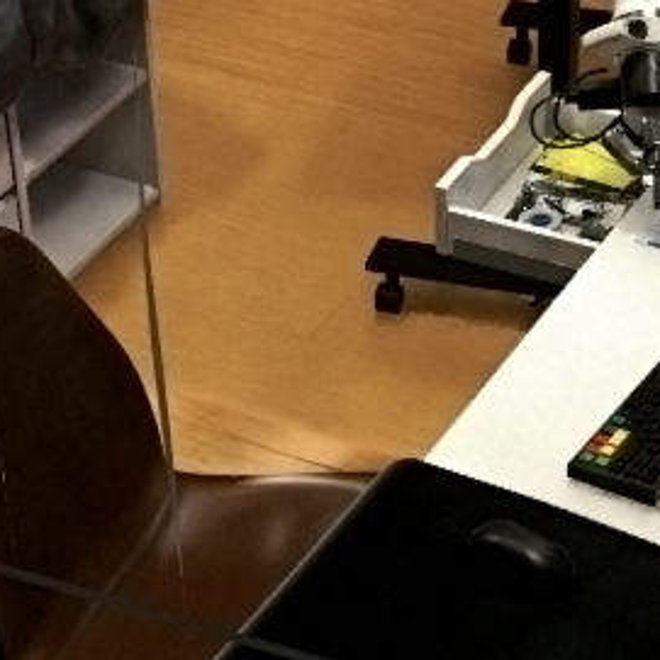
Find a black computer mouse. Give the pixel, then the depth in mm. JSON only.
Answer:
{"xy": [515, 549], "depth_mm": 2514}

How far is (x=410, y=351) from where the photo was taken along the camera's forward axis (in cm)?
413.8

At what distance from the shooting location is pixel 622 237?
9.945 ft

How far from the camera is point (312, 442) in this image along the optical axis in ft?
12.96

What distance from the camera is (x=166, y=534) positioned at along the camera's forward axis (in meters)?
3.06

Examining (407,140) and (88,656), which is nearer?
(88,656)

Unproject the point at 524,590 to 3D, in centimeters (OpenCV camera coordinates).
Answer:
(19.3, 25.9, 251.0)

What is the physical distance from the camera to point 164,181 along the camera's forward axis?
4497 millimetres

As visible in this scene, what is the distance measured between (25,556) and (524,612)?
0.68 meters

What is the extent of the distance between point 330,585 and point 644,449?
37.5cm

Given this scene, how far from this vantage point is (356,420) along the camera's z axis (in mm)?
3994

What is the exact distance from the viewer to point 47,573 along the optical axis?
2.93 m

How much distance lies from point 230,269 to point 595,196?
43.98 inches

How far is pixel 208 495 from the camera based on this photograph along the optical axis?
3.08 meters

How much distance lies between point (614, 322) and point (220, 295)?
1.49 meters

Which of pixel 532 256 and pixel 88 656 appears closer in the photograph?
pixel 88 656

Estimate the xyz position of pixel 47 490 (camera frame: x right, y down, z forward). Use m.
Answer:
(-0.328, 0.186, 2.950)
